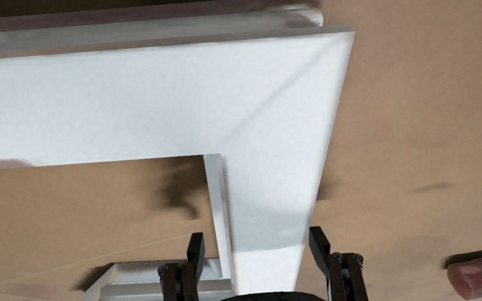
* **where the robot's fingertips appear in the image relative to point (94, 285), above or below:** above
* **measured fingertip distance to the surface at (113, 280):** 0.134 m
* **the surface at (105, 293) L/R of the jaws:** left
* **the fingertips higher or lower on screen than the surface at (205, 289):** higher
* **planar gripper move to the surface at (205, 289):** left 0.039 m and down 0.068 m
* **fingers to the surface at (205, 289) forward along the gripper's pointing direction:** 0.023 m
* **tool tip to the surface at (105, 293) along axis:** 0.024 m
